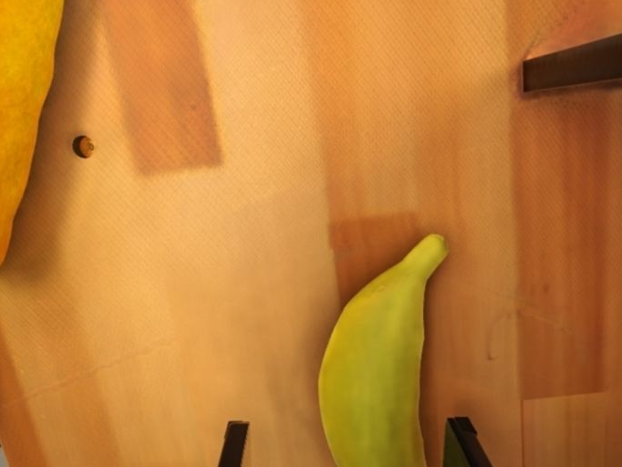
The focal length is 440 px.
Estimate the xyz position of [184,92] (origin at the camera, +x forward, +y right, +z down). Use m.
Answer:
(0.137, -0.039, -0.044)

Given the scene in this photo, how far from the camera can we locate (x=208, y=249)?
0.149m

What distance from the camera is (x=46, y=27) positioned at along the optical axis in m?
0.118

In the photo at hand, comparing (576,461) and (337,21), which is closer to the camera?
(337,21)

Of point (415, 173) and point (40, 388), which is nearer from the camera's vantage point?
point (415, 173)

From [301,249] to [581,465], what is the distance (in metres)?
0.134

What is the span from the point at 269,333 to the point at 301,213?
45 mm

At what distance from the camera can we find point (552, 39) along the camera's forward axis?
0.432 feet

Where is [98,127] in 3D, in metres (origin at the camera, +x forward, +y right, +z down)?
(0.140, -0.068, -0.034)

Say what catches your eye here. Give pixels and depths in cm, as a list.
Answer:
- banana [377,337]: 13.1 cm

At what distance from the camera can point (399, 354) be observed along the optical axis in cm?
13.2

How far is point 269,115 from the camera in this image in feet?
0.453

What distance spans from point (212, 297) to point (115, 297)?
34mm

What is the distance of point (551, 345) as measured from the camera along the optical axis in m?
0.155

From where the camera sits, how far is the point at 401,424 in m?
0.137

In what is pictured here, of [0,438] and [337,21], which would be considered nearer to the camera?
[337,21]

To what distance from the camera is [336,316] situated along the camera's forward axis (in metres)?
0.154

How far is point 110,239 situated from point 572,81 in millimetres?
144
